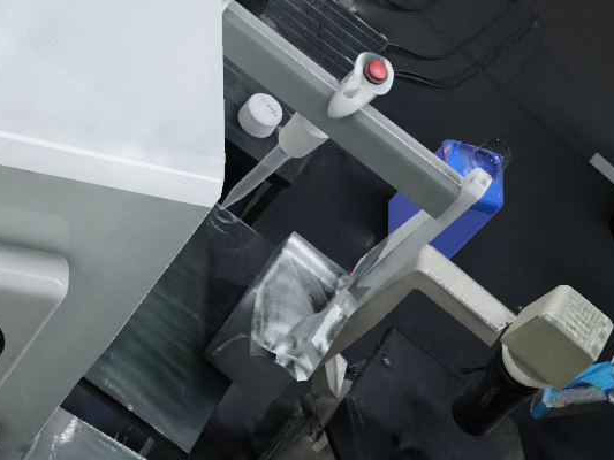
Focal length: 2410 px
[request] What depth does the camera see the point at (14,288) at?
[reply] 1.81m or so.
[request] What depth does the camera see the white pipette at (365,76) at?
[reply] 2.04m or so.
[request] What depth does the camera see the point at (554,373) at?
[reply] 2.16m or so.
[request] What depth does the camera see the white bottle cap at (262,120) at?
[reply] 2.45m or so.
